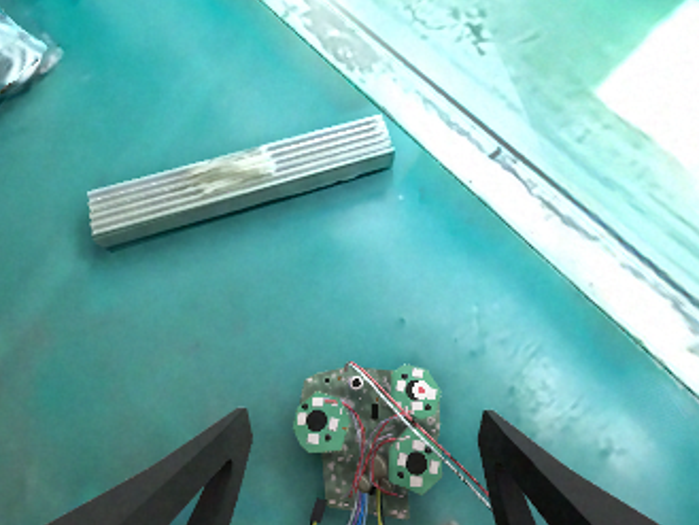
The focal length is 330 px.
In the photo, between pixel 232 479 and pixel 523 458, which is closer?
pixel 523 458

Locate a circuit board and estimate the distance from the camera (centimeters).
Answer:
[372,462], 11.1 centimeters

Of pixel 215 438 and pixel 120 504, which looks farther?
pixel 215 438

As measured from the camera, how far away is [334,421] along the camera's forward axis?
0.368 feet

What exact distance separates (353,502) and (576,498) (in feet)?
0.27

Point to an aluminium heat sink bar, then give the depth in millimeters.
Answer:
[357, 145], 166 millimeters

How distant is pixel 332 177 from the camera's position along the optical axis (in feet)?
0.55

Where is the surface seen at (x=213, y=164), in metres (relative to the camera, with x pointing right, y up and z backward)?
(-0.062, 0.044, -0.168)

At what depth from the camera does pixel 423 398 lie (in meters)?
0.11

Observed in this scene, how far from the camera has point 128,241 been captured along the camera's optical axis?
0.16 metres

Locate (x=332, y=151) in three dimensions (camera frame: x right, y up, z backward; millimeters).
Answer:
(-6, 52, -168)

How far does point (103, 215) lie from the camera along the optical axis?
0.16 metres

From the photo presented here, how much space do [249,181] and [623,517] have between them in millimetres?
167

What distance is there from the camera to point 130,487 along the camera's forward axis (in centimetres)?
6.2

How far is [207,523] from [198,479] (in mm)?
18

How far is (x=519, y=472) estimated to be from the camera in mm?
69

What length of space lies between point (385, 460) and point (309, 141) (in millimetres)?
146

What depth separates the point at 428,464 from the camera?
105 millimetres
